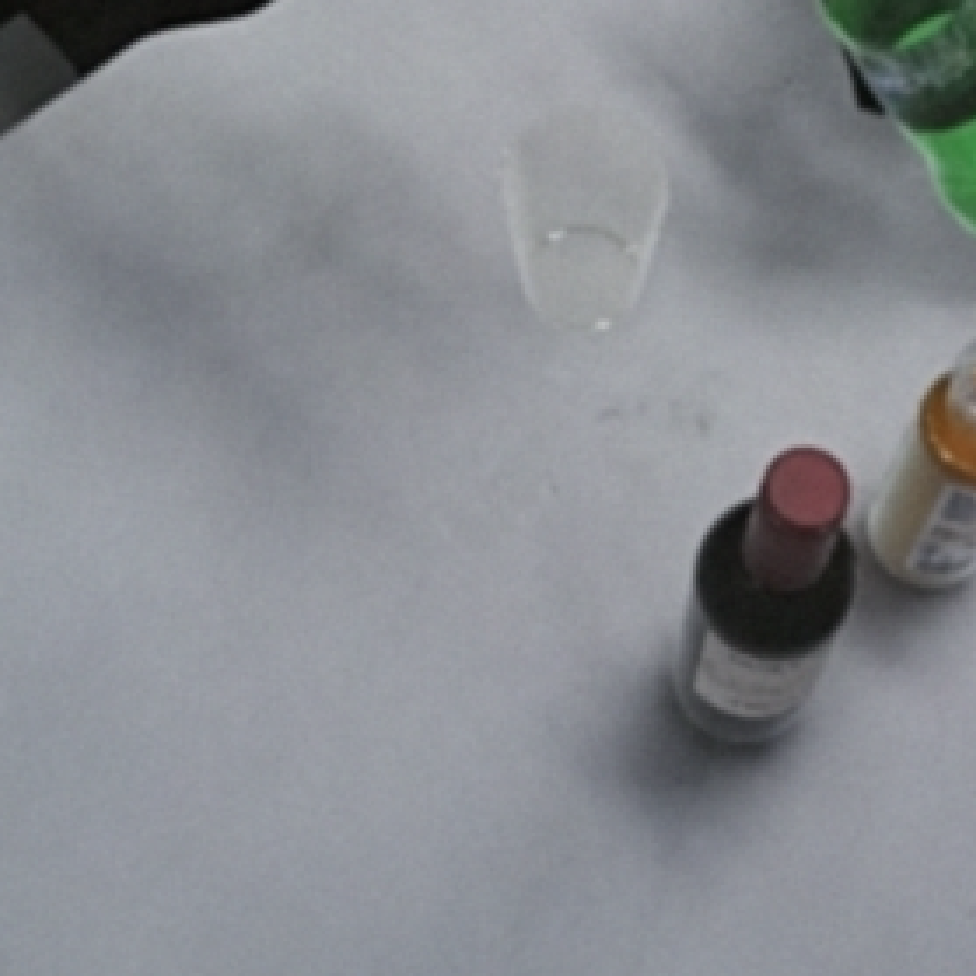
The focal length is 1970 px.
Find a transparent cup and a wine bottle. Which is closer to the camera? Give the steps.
Transparent cup: pixel (603, 232), depth ~ 93.7 cm
Wine bottle: pixel (792, 592), depth ~ 69.7 cm
Depths: 69.7 < 93.7
Answer: wine bottle
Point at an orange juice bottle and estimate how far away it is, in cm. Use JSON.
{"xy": [935, 519], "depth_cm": 80.6}
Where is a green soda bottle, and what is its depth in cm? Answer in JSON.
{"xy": [967, 131], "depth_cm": 82.7}
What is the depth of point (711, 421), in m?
0.906
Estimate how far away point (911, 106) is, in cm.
81.3
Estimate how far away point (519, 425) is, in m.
0.896
